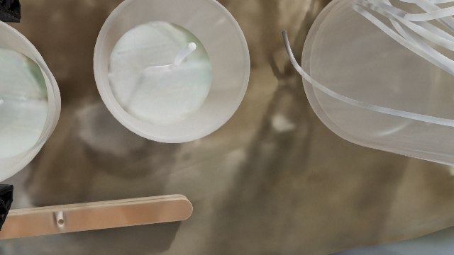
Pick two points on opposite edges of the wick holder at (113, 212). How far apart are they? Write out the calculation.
Actual span ≈ 1.1 cm
Opposite edges: (94, 206), (97, 229)
Span in the image = √((97 - 94)² + (229 - 206)²) = 23 px
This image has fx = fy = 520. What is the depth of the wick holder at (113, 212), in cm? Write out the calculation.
Depth = focal length × actual span / span in the image = 520 × 1.1 / 23 = 24.9 cm
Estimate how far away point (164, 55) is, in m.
0.23
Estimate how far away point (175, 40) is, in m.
0.23
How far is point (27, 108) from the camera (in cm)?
21.5
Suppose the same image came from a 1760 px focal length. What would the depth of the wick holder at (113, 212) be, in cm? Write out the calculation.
Depth = focal length × actual span / span in the image = 1760 × 1.1 / 23 = 84.2 cm
